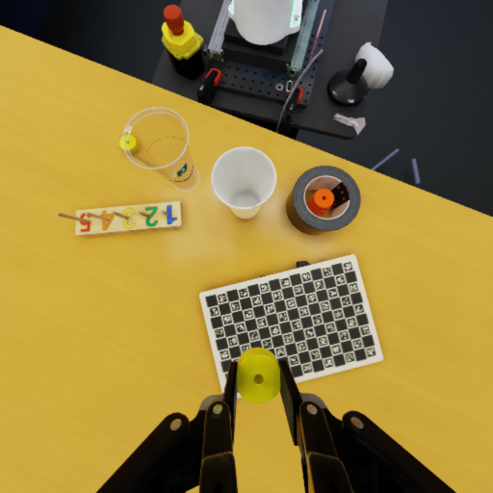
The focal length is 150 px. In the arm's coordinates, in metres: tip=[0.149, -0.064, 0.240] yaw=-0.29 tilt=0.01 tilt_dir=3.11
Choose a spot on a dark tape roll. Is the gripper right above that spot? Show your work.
Dark tape roll: at (342, 197)
Where the gripper would land: (252, 309)
Gap right in the picture ≈ 0.164 m
Gap up in the picture ≈ 0.203 m
Picture right, in the arm's axes = (cos(yaw), sin(yaw)) = (cos(-0.29), sin(-0.29)) = (0.958, -0.286)
Picture up, in the arm's axes = (-sin(yaw), cos(yaw)) = (0.286, 0.958)
Move = gap right × picture right + gap up × picture up = 0.164 × (0.958, -0.286) + 0.203 × (0.286, 0.958) = (0.215, 0.148) m
Goal = tip + move = (0.149, -0.064) + (0.215, 0.148) = (0.364, 0.084) m
Distance to move = √(0.215² + 0.148²) = 0.261 m
Lined up (within 0.02 m)? 0.261 ≥ 0.02, so no
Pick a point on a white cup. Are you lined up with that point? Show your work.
White cup: at (243, 169)
Where the gripper would land: (252, 309)
Gap right in the picture ≈ -0.017 m
Gap up in the picture ≈ 0.236 m
Picture right, in the arm's axes = (cos(yaw), sin(yaw)) = (cos(-0.29), sin(-0.29)) = (0.958, -0.286)
Picture up, in the arm's axes = (-sin(yaw), cos(yaw)) = (0.286, 0.958)
Move = gap right × picture right + gap up × picture up = -0.017 × (0.958, -0.286) + 0.236 × (0.286, 0.958) = (0.051, 0.231) m
Goal = tip + move = (0.149, -0.064) + (0.051, 0.231) = (0.200, 0.167) m
Distance to move = √(0.051² + 0.231²) = 0.237 m
Lined up (within 0.02 m)? 0.237 ≥ 0.02, so no
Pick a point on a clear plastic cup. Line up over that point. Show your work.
Clear plastic cup: at (156, 132)
Where the gripper would land: (252, 309)
Gap right in the picture ≈ -0.158 m
Gap up in the picture ≈ 0.296 m
Picture right, in the arm's axes = (cos(yaw), sin(yaw)) = (cos(-0.29), sin(-0.29)) = (0.958, -0.286)
Picture up, in the arm's axes = (-sin(yaw), cos(yaw)) = (0.286, 0.958)
Move = gap right × picture right + gap up × picture up = -0.158 × (0.958, -0.286) + 0.296 × (0.286, 0.958) = (-0.067, 0.329) m
Goal = tip + move = (0.149, -0.064) + (-0.067, 0.329) = (0.082, 0.265) m
Distance to move = √((-0.067)² + 0.329²) = 0.336 m
Lined up already (within 0.02 m)? 0.336 ≥ 0.02, so no
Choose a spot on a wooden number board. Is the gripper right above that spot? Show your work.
Wooden number board: at (107, 216)
Where the gripper would land: (252, 309)
Gap right in the picture ≈ -0.291 m
Gap up in the picture ≈ 0.176 m
Picture right, in the arm's axes = (cos(yaw), sin(yaw)) = (cos(-0.29), sin(-0.29)) = (0.958, -0.286)
Picture up, in the arm's axes = (-sin(yaw), cos(yaw)) = (0.286, 0.958)
Move = gap right × picture right + gap up × picture up = -0.291 × (0.958, -0.286) + 0.176 × (0.286, 0.958) = (-0.228, 0.252) m
Goal = tip + move = (0.149, -0.064) + (-0.228, 0.252) = (-0.079, 0.188) m
Distance to move = √((-0.228)² + 0.252²) = 0.340 m
Lined up (within 0.02 m)? 0.340 ≥ 0.02, so no
